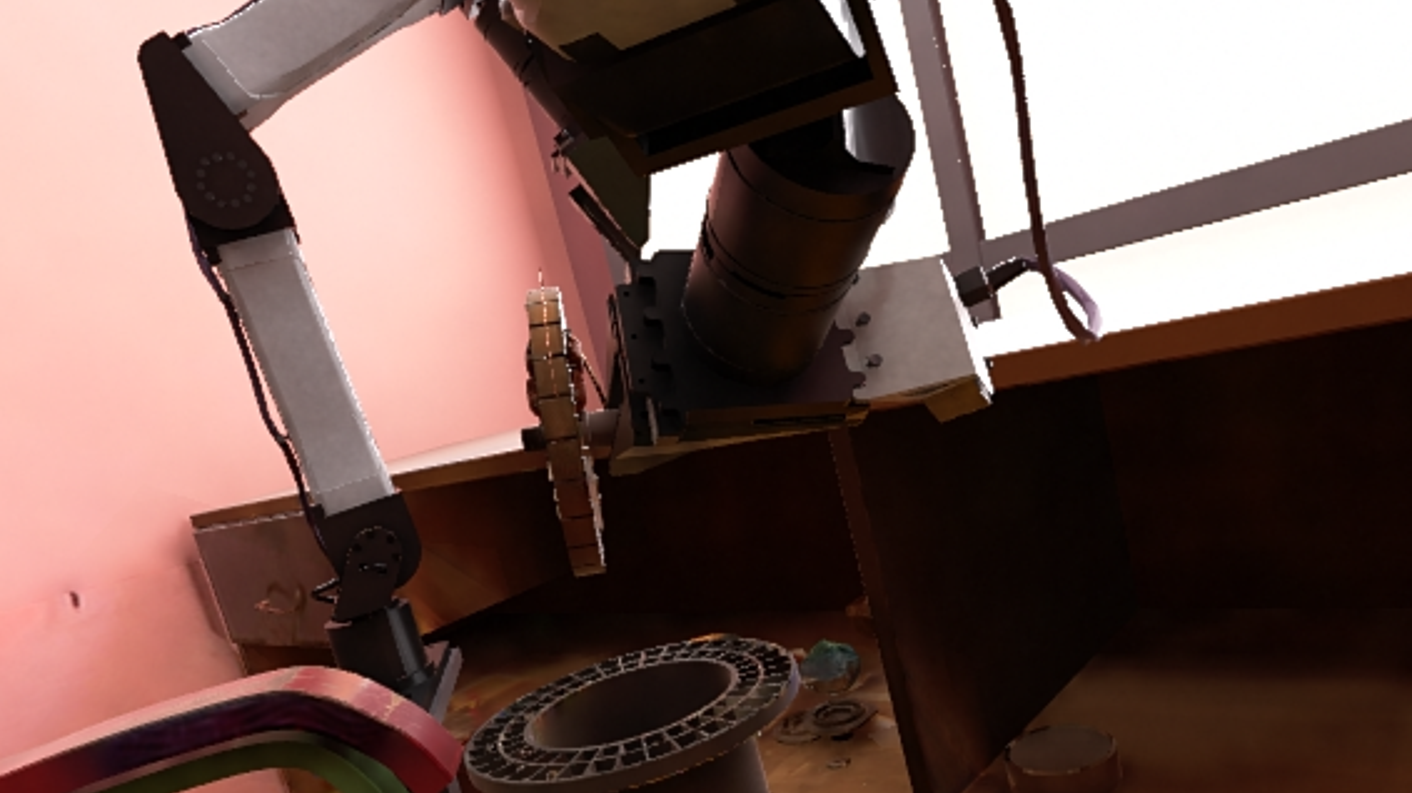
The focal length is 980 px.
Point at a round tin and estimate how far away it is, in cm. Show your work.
Pixel: (1081, 776)
Endpoints: (1008, 776), (1117, 754)
Apparent size = √((1117 - 1008)² + (776 - 754)²) = 111 px
Actual size ≈ 8.0 cm
Distance = focal length · actual size / apparent size = 980 · 8.0 / 111 = 70.6 cm
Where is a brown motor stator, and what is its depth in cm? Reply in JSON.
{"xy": [547, 360], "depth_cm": 38.0}
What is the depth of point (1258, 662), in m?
0.861
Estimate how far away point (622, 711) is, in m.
0.516
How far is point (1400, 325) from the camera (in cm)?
83.5
